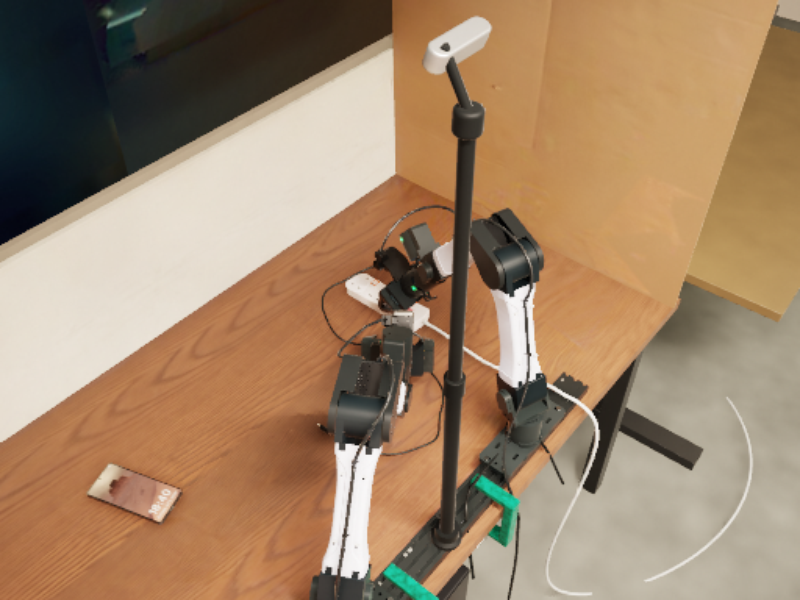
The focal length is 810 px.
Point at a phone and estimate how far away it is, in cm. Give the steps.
Position in the image: (136, 499)
Endpoints: (127, 512), (142, 474)
Apparent size = √((142 - 127)² + (512 - 474)²) = 41 px
True size ≈ 7.6 cm
Depth = focal length × true size / apparent size = 810 × 7.6 / 41 = 150.1 cm
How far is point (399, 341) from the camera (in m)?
1.421
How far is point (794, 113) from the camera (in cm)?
251.3
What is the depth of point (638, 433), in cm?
247.4
